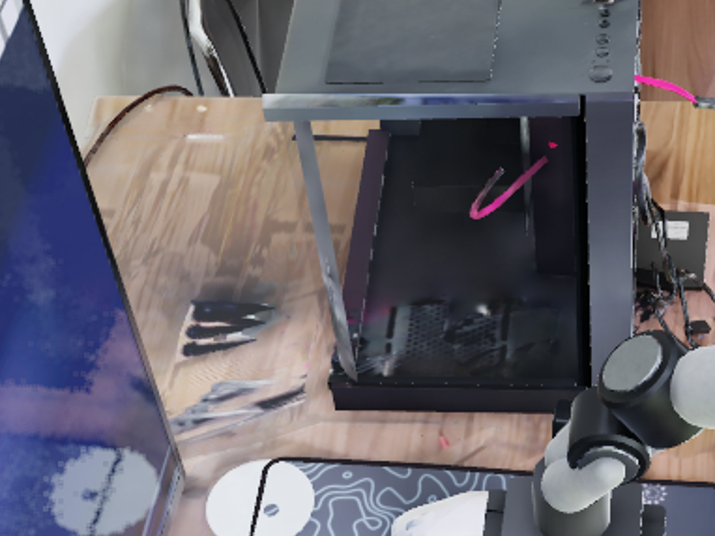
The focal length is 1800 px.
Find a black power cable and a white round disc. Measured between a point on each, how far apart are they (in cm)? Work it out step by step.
Black power cable: pixel (648, 278), depth ≈ 170.5 cm
White round disc: pixel (272, 533), depth ≈ 159.9 cm
Difference across the image ≈ 42.3 cm
Depth difference = 170.5 − 159.9 = 10.6 cm
Total distance = √(difference across the image² + depth difference²) = √(42.3² + 10.6²) = 43.6 cm
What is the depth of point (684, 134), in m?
1.850
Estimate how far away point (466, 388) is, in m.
1.636
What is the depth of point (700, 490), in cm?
157.7
